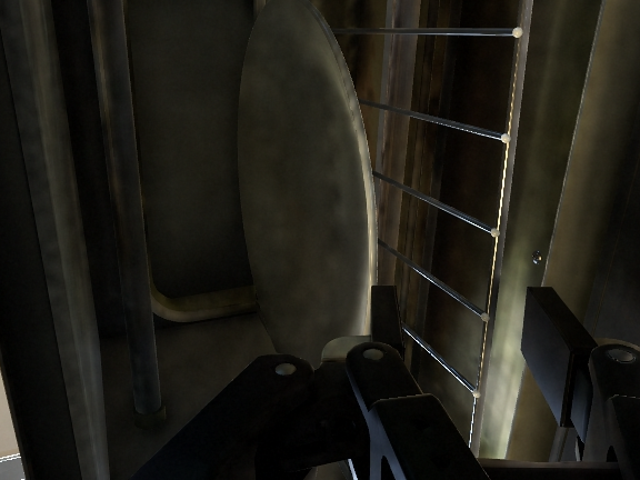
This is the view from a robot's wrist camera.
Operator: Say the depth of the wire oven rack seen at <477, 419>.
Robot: Roughly 16.5 cm.
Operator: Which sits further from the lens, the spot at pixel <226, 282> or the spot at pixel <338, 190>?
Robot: The spot at pixel <226, 282> lies farther out.
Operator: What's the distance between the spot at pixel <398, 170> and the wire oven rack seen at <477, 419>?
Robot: Roughly 14.0 cm in a straight line.
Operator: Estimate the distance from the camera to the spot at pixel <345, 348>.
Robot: Depth: 13.5 cm.
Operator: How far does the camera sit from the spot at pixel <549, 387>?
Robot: Maybe 14.1 cm.
